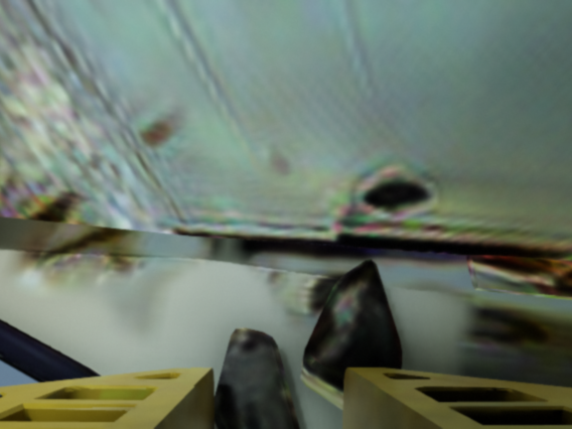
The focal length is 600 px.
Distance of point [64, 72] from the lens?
3.1 inches

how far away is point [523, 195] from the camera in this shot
3.5 inches

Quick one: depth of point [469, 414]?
2.3 inches

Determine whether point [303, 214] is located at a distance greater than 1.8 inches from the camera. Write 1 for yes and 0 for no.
1

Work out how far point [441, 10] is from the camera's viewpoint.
2.7 inches

